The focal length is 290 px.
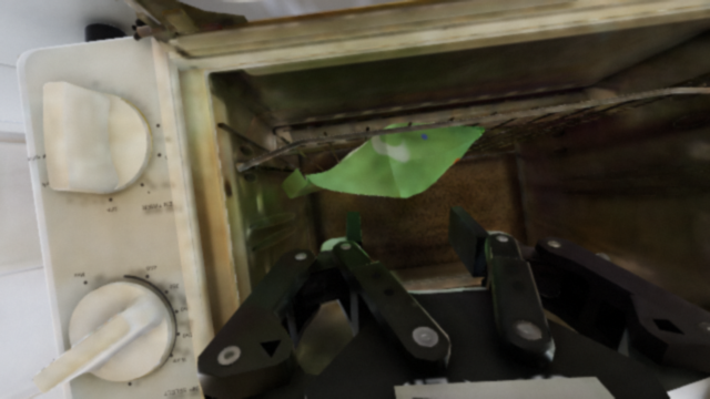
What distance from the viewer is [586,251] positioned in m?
0.112

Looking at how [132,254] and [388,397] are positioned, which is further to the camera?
[132,254]

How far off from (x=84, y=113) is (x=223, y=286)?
8.2cm

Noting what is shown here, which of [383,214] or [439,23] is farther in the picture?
[383,214]

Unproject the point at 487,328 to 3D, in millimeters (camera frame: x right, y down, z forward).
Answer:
(37, 36, 81)

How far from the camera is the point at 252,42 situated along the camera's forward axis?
4.62 inches

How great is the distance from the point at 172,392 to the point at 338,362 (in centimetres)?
9.0

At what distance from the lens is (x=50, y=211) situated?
11.8cm

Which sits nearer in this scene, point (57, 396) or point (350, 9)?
point (350, 9)

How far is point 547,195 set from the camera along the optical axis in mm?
295

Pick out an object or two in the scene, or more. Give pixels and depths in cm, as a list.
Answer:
- oven rack (447, 123): 13.7 cm
- green snack pack (429, 156): 14.1 cm

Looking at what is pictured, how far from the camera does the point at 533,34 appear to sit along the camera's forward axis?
0.430 feet

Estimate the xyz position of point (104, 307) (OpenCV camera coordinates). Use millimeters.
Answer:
(-97, 42, 113)

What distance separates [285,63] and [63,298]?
0.434 ft

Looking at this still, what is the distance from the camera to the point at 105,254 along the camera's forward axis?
11.8 centimetres

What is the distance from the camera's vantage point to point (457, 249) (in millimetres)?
157

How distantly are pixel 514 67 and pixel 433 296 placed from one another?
14.4 centimetres

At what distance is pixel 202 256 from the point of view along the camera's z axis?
0.123 m
